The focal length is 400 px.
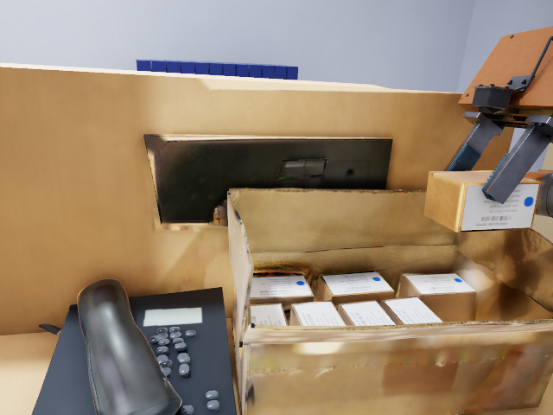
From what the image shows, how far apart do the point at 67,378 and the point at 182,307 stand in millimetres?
136

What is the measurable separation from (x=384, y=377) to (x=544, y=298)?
198 millimetres

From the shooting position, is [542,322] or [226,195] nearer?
[542,322]

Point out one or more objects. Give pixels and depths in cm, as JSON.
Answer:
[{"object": "desk phone handset", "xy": [111, 326], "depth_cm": 40.3}, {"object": "small brown box", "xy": [466, 213], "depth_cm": 38.0}]

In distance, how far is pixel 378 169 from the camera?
1.649 feet

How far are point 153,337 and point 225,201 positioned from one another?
17.0cm

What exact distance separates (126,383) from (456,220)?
334mm

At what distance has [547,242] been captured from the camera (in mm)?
412

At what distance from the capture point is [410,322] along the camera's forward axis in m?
0.44

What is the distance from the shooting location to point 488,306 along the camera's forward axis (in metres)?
0.50

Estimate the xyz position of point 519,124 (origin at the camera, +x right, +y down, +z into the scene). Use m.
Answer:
(0.244, -0.083, 0.402)

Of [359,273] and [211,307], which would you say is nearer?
[211,307]

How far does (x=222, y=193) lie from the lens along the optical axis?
1.554ft

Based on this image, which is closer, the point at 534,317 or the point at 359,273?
the point at 534,317

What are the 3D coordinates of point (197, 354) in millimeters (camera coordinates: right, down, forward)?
(-83, 153, 419)

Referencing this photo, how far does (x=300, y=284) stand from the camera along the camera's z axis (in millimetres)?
498

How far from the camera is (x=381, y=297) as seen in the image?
496 mm

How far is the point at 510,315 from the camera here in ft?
1.53
